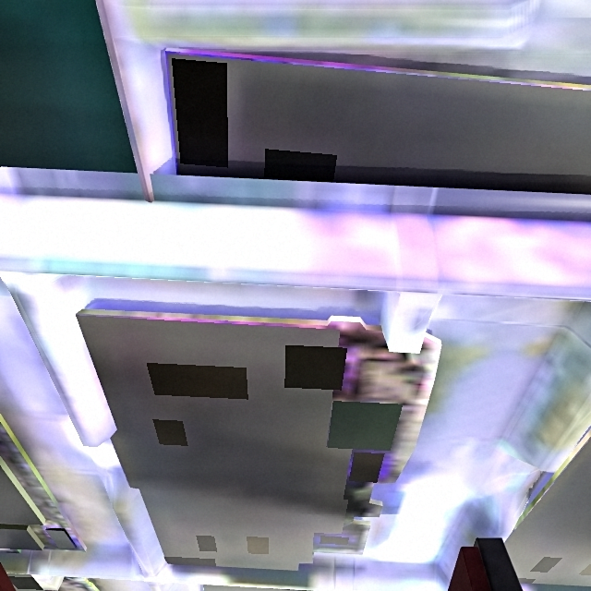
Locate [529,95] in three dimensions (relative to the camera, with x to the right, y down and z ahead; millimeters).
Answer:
(28, -24, 67)

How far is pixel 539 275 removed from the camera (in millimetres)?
68

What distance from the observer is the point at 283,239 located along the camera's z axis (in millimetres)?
71

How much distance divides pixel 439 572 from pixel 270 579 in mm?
44

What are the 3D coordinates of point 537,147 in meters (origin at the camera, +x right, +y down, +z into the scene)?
(0.031, -0.019, 0.071)

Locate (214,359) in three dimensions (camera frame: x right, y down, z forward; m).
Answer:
(-0.012, 0.010, 0.084)

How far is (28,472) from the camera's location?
4.56 inches

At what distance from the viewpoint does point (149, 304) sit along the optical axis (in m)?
0.081

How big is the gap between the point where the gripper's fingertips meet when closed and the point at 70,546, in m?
0.054

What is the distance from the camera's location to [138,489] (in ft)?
0.379

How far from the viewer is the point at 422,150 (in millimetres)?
72

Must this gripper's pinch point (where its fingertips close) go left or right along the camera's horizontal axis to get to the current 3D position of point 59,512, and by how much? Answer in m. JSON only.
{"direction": "left", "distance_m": 0.042}

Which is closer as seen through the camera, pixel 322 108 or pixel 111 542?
pixel 322 108

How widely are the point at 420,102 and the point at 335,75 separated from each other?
0.011m

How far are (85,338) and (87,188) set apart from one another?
22 mm

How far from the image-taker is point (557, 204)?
0.239 feet

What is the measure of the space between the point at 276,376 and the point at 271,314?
1.1 centimetres

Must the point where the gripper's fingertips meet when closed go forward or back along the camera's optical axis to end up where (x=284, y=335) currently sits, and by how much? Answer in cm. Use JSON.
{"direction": "back", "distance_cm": 3.8}

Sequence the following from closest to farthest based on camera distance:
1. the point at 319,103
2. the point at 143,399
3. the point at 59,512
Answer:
the point at 319,103
the point at 143,399
the point at 59,512

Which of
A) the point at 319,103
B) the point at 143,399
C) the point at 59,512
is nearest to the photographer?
the point at 319,103

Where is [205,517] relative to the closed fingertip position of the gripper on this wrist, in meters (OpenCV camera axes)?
(-0.008, 0.003, 0.006)

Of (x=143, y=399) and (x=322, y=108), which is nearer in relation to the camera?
(x=322, y=108)

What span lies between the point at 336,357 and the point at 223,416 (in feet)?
0.082

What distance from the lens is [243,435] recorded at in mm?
99

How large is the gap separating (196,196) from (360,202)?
0.072 feet

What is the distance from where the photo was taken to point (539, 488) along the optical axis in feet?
0.375
